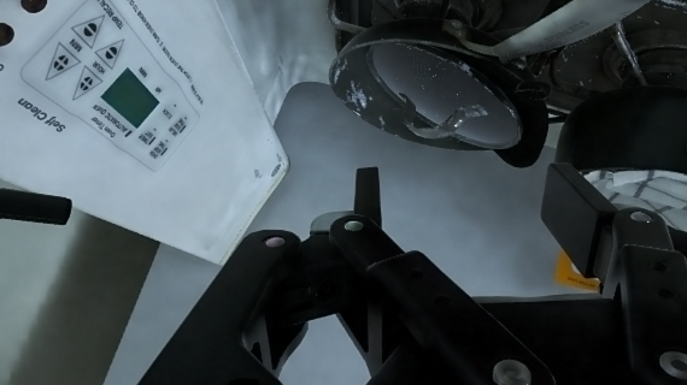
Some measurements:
1. Left or right of the gripper: the frying pan at (580, 18)?
The frying pan at (580, 18) is positioned to the gripper's right.
2. In the wrist camera, up or down from the end effector centerline, how far is the frying pan at (580, 18)?
In the wrist view, the vertical jog that puts the tool tip in line with the frying pan at (580, 18) is 4.4 cm up.
3. Is 20 cm more than the distance from the fingertips to the black pan at (623, 138)?
nope
